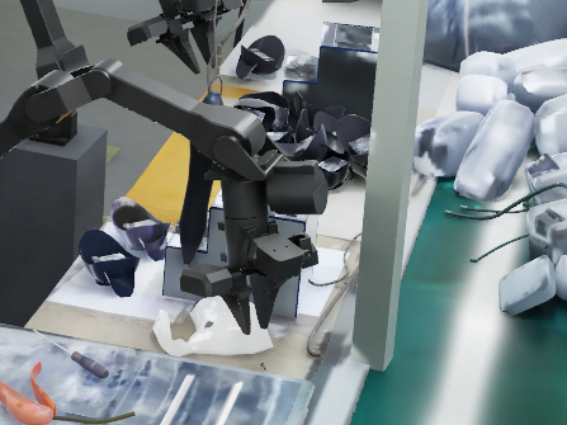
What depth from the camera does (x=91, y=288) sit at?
238.1 cm

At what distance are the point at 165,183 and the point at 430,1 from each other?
84.9 cm

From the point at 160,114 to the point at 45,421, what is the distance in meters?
0.425

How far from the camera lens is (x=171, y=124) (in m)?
2.143

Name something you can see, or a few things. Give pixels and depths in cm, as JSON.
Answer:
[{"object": "puffy elongated block", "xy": [510, 118], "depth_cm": 281.2}]

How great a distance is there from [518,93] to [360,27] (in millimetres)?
303

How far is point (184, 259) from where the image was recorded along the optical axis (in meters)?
2.320

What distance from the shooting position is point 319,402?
2166 millimetres

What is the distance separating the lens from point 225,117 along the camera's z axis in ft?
6.985

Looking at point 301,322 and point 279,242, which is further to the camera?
point 301,322

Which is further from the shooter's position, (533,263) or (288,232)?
(533,263)

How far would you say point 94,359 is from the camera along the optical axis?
2099 millimetres

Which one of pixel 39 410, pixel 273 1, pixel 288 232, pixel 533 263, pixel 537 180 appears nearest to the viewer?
pixel 39 410

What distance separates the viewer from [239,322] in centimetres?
220.0

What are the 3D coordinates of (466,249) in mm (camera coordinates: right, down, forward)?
(277, 56, 2613)

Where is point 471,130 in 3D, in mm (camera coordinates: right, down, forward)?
(311, -137, 2855)

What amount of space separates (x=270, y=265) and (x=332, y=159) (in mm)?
662

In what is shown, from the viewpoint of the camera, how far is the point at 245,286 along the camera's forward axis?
7.095ft
